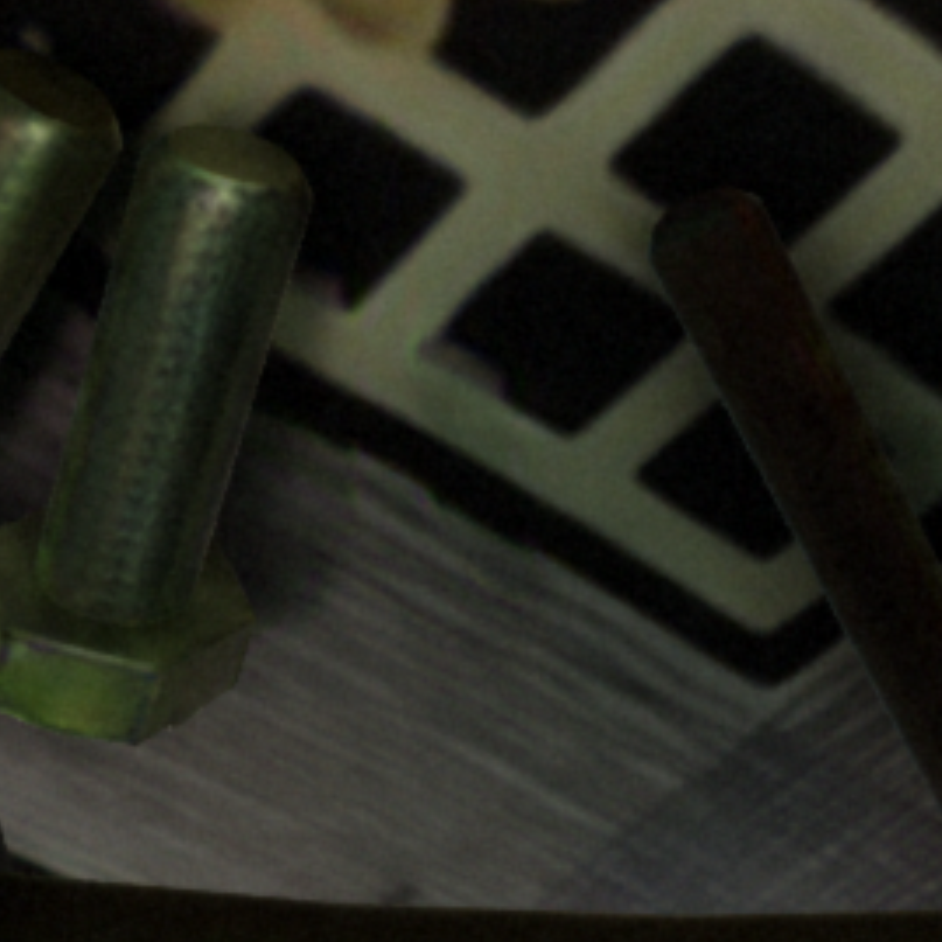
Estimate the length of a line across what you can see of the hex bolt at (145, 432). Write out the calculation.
Physical size: about 4.6 cm
Endpoints: (74, 738), (218, 126)
Apparent size = sqrt((218 - 74)^2 + (738 - 126)^2) = 629 px
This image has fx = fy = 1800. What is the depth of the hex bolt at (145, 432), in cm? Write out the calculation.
Depth = focal length * physical size / apparent size = 1800 * 4.6 / 629 = 13.2 cm
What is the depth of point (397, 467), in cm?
14.4
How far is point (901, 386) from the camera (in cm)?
14.1
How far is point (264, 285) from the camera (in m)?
0.123
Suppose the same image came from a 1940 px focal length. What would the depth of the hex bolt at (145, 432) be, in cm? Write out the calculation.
Depth = focal length * physical size / apparent size = 1940 * 4.6 / 629 = 14.2 cm
